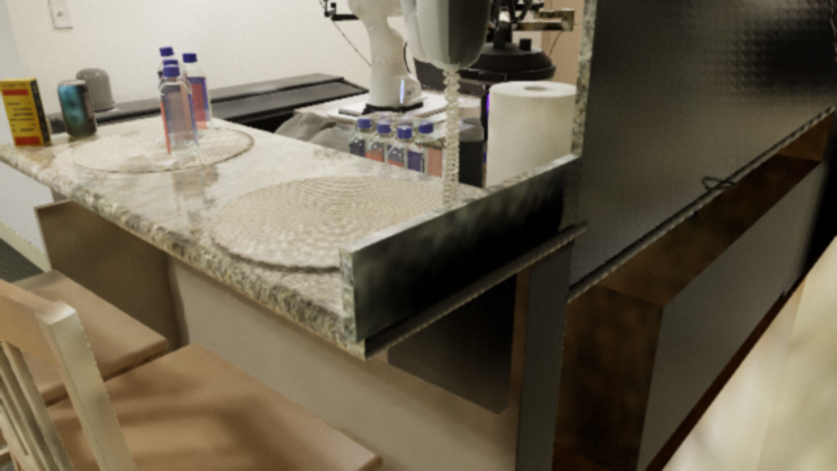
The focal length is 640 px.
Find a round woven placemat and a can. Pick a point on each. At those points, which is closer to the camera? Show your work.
Round woven placemat: at (113, 155), depth ≈ 131.6 cm
Can: at (77, 117), depth ≈ 144.8 cm
Depths: 131.6 < 144.8
Closer to the camera: round woven placemat
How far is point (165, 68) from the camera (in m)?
1.232
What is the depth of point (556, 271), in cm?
97.4
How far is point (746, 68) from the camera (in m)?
1.429
